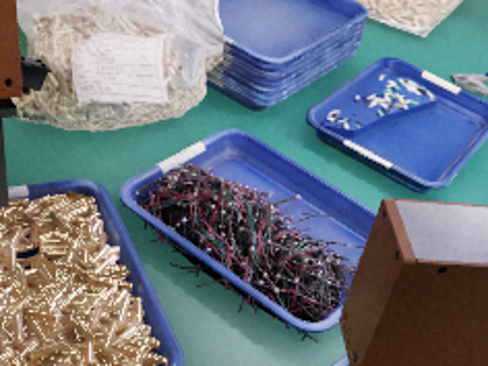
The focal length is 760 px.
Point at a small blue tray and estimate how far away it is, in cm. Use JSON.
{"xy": [418, 141], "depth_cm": 84.8}
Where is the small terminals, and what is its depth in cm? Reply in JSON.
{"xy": [389, 89], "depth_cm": 90.2}
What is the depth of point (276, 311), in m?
0.57
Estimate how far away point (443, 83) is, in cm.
92.2
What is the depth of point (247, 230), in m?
0.61
